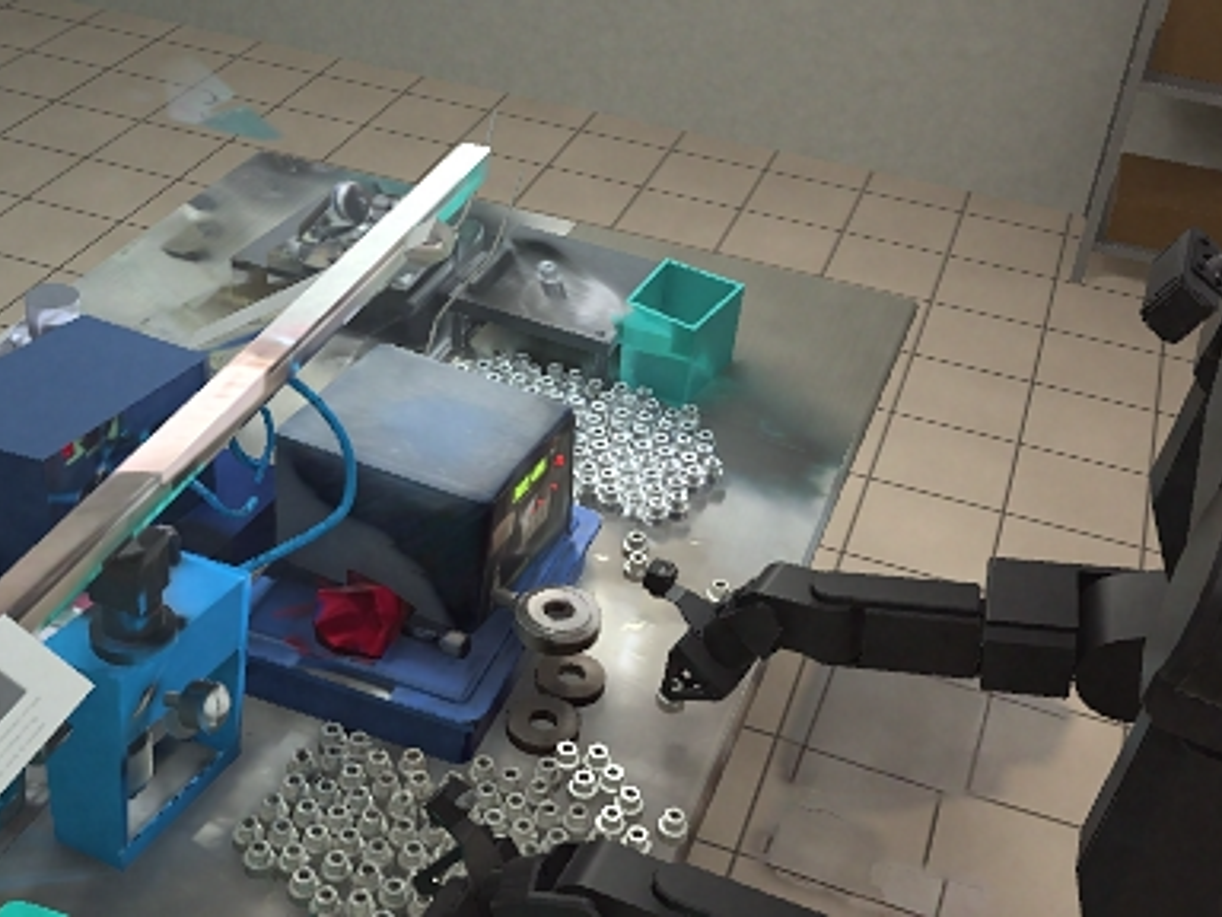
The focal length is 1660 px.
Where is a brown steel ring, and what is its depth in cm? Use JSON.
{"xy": [529, 708], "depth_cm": 168.2}
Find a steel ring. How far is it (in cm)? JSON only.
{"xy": [548, 625], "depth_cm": 164.7}
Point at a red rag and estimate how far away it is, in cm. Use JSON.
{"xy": [342, 622], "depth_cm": 162.5}
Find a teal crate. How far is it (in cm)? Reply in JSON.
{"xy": [676, 335], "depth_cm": 216.3}
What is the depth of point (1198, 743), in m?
0.92
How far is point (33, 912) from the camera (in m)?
1.29
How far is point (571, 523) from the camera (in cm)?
182.2
